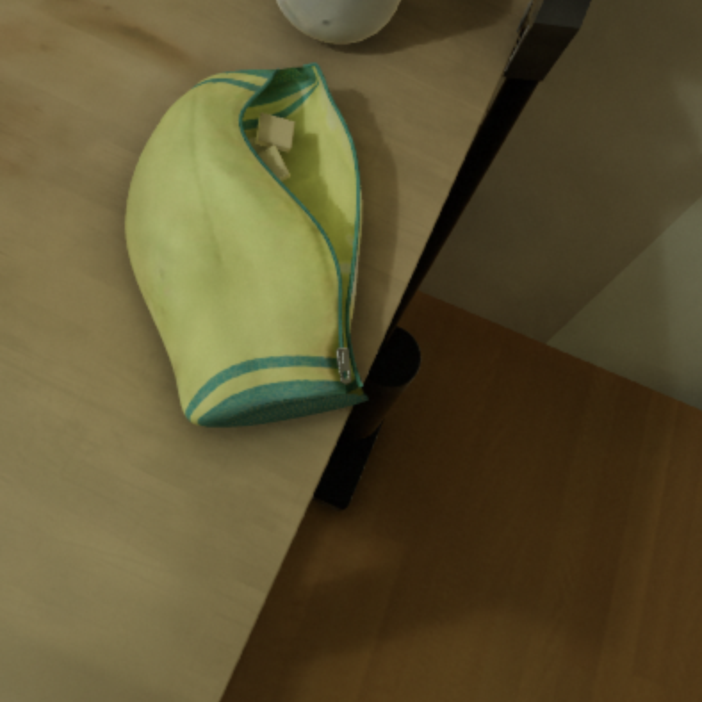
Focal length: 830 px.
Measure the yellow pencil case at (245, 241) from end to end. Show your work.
True size ≈ 18.0 cm
Endpoints: (229, 71), (264, 423)
Size in the image = √((264 - 229)² + (423 - 71)²) = 354 px
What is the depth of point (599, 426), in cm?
145.9
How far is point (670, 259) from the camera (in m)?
1.177
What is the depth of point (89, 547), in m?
0.359
